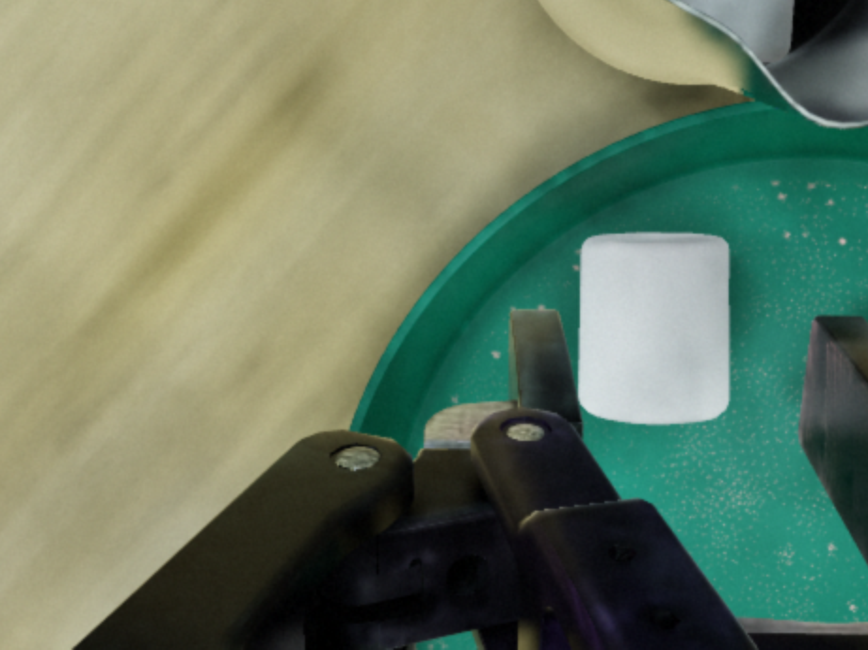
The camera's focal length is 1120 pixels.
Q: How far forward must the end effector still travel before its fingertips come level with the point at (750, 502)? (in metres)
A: Roughly 0.042m ahead of the tips.
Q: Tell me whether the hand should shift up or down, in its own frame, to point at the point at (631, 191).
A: You'd move up.
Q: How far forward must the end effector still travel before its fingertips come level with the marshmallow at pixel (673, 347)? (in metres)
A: Roughly 0.024m ahead of the tips.
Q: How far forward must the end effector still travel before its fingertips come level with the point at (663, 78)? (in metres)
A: Roughly 0.053m ahead of the tips.
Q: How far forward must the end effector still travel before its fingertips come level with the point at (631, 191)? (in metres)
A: Roughly 0.056m ahead of the tips.
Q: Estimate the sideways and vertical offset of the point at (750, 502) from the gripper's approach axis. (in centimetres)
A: It's 2.5cm to the right and 5.0cm down.
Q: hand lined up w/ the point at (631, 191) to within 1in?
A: Yes.
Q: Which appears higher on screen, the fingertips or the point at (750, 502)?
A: In the image, the fingertips appear higher than the point at (750, 502).
